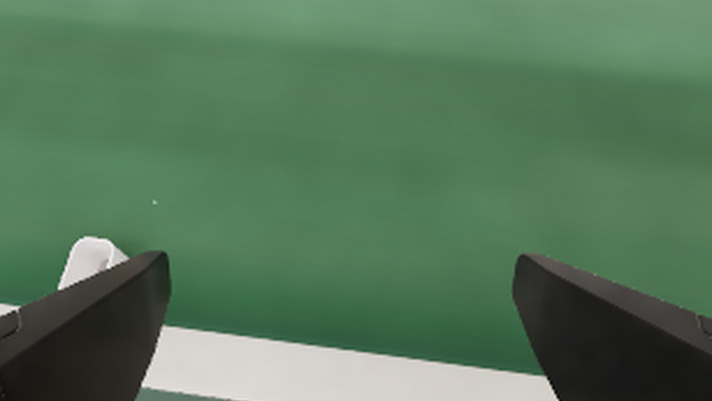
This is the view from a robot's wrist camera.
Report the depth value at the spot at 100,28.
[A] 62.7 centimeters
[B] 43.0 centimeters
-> [B] 43.0 centimeters
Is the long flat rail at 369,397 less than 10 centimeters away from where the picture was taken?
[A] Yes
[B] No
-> [B] No
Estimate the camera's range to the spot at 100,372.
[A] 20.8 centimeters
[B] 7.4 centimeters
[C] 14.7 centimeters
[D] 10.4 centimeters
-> [B] 7.4 centimeters
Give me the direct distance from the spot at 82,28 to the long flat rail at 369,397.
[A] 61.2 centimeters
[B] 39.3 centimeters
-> [B] 39.3 centimeters
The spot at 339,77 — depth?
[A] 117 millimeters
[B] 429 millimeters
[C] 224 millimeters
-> [B] 429 millimeters
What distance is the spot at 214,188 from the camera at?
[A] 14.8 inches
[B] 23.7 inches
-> [A] 14.8 inches
